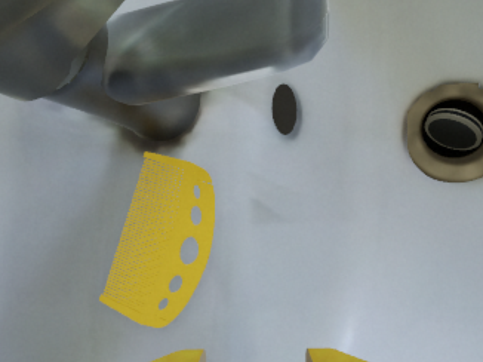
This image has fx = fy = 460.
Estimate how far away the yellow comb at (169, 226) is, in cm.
23.8
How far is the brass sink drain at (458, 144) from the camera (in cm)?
31.6
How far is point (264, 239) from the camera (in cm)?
25.4
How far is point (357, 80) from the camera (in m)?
0.329
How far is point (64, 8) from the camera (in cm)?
12.9
